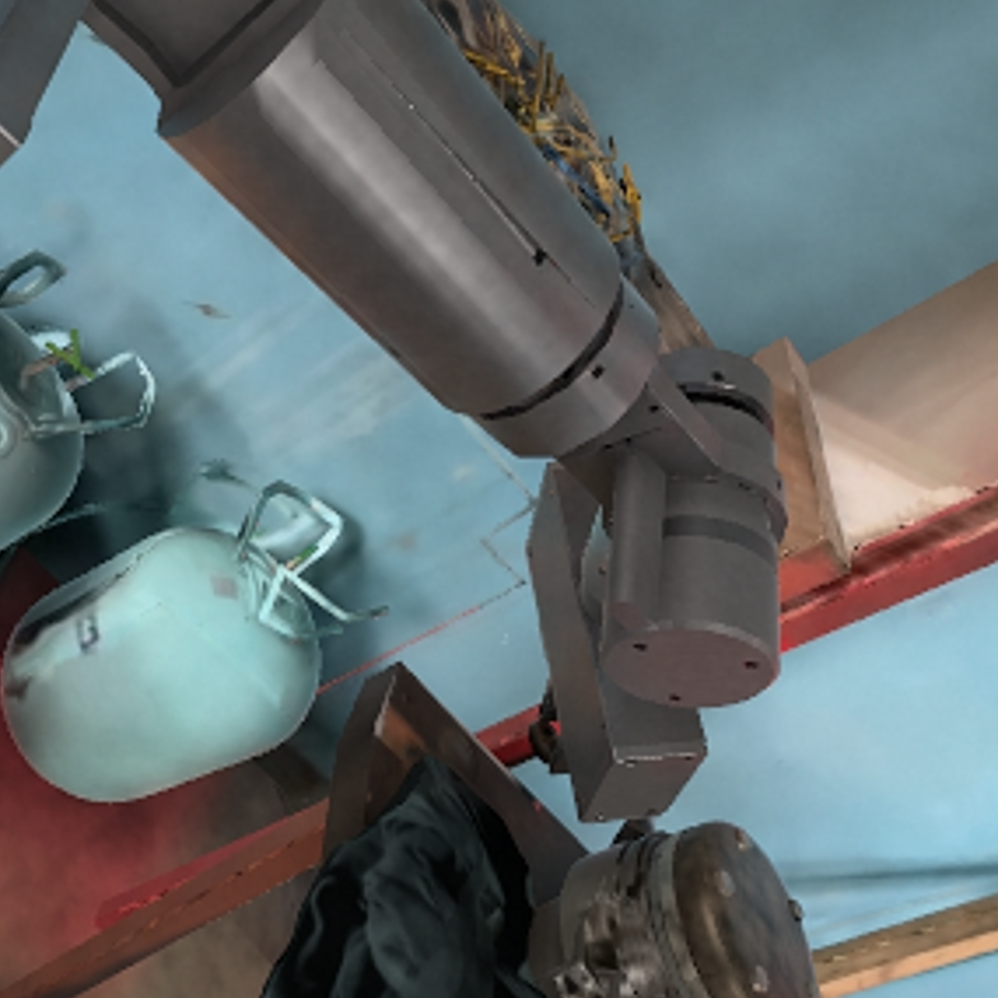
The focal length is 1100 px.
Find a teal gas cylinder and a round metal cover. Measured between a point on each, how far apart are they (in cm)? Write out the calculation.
Teal gas cylinder: pixel (106, 670), depth ~ 100.3 cm
Round metal cover: pixel (747, 954), depth ~ 56.3 cm
Difference in the image plane ~ 46.3 cm
Depth difference = 100.3 - 56.3 = 44.0 cm
Distance = sqrt(difference in the image plane**2 + depth difference**2) = sqrt(46.3**2 + 44.0**2) = 63.9 cm
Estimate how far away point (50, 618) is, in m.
1.064
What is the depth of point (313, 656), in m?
1.101
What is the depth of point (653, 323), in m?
0.330
